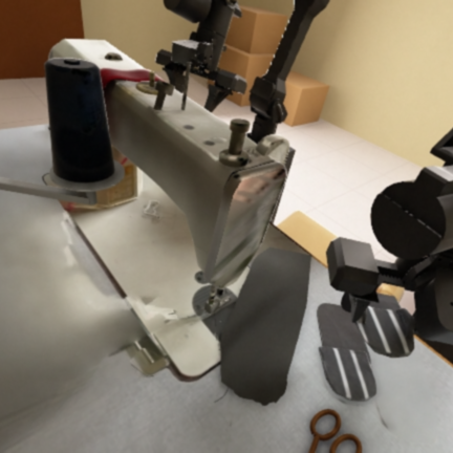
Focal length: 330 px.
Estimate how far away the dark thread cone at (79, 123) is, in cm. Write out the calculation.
Actual size ~ 13.2 cm
Edge pixels: (74, 58), (85, 183)
Size in the image = sqrt((85 - 74)**2 + (183 - 58)**2) = 125 px
Depth = focal length * actual size / size in the image = 330 * 13.2 / 125 = 34.8 cm
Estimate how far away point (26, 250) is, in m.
0.488
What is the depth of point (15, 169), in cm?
64.2
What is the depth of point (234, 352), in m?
0.407
